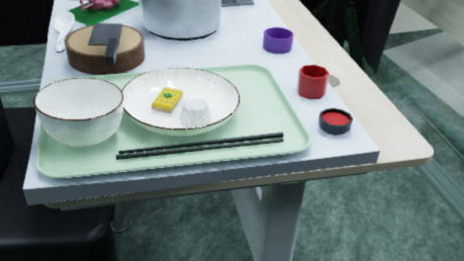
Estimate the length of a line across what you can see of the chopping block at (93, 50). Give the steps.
Real size: about 13.5 cm
Edges: (65, 50), (144, 50)
Size in pixels = 144 - 65 = 79 px
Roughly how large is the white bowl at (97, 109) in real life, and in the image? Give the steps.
Real size: about 10.7 cm
Edges: (36, 112), (122, 112)
Size in pixels = 122 - 36 = 86 px
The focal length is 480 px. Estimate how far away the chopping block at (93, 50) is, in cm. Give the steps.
Depth = focal length * real size / size in pixels = 480 * 13.5 / 79 = 82.0 cm
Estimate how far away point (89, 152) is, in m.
0.666
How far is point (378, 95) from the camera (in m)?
0.878
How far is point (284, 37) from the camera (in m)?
0.968
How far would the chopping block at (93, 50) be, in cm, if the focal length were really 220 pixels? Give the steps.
Depth = focal length * real size / size in pixels = 220 * 13.5 / 79 = 37.6 cm
